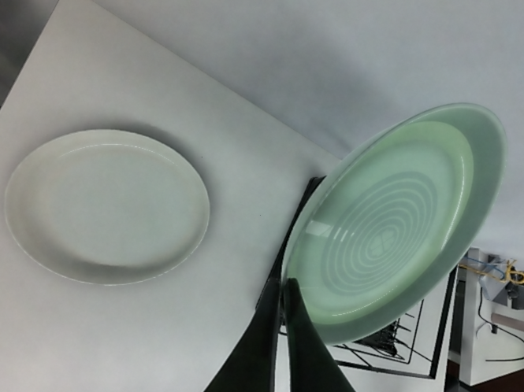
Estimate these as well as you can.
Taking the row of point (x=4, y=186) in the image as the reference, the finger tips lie below it.
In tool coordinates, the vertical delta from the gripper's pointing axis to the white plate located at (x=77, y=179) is 2.6 centimeters up.
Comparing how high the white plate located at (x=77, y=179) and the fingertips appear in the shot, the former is higher.
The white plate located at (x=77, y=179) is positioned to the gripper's left.
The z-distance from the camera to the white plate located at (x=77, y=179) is 21.5 centimeters.
